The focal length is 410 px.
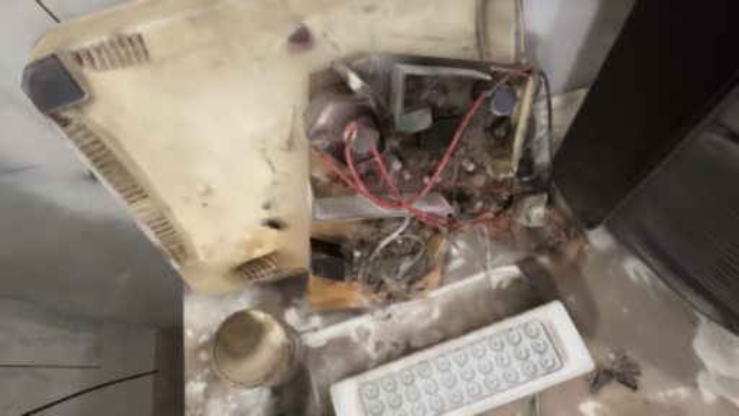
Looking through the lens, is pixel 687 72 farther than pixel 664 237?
No

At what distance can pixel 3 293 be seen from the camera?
86.8cm

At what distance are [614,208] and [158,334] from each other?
1.42 metres

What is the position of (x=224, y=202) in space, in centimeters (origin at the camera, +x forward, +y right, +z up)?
(41.1, -14.7, 0.5)

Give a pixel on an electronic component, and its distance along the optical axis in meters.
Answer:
[537,223], 0.470 meters

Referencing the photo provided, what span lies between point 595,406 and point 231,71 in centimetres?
46.9

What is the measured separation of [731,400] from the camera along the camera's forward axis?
0.40 m

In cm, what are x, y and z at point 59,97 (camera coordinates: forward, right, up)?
(31.3, -23.9, 8.5)

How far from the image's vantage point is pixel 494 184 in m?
0.42

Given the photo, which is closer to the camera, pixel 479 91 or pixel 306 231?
pixel 479 91

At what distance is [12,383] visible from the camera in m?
0.86

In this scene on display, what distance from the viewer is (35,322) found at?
0.95m

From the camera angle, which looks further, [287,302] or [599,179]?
[287,302]

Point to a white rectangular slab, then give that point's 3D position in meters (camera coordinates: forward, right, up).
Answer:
[508,357], at (0.397, 0.136, -0.146)

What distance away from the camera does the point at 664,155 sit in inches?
12.62

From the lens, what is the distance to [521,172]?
20.23 inches

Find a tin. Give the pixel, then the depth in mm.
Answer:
(243, 351), 406 mm

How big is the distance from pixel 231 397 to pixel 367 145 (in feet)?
1.15

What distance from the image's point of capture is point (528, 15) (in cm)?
44.5

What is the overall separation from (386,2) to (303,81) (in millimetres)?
91
